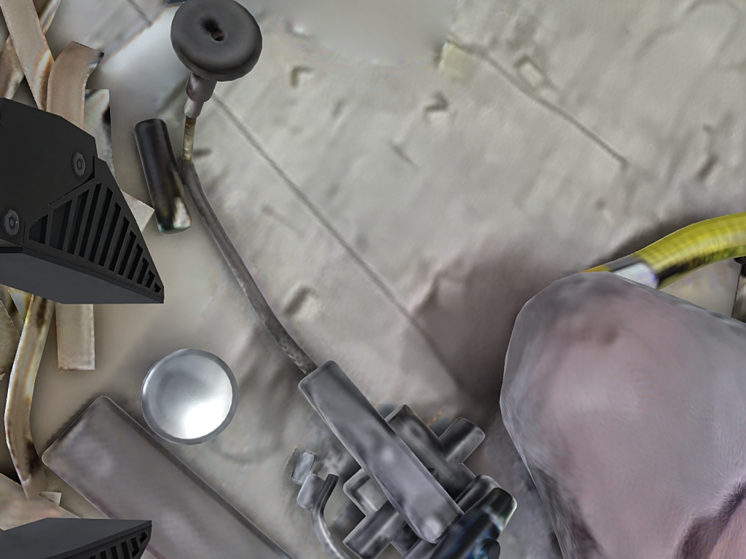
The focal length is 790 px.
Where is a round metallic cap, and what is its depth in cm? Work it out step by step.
Location: (200, 401)
Edge pixels: (154, 431), (224, 361)
Apparent size = √((224 - 154)² + (431 - 361)²) = 99 px
Real size ≈ 3.1 cm
Depth = focal length · real size / apparent size = 790 · 3.1 / 99 = 24.7 cm
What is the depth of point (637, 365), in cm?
28.2
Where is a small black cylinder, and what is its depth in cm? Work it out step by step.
Location: (161, 159)
Edge pixels: (148, 119), (177, 232)
Apparent size = √((177 - 148)² + (232 - 119)²) = 117 px
Real size ≈ 4.5 cm
Depth = focal length · real size / apparent size = 790 · 4.5 / 117 = 30.4 cm
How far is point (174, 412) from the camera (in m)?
0.25
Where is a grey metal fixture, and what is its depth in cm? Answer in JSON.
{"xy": [456, 509], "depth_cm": 27.5}
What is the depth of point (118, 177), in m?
0.31
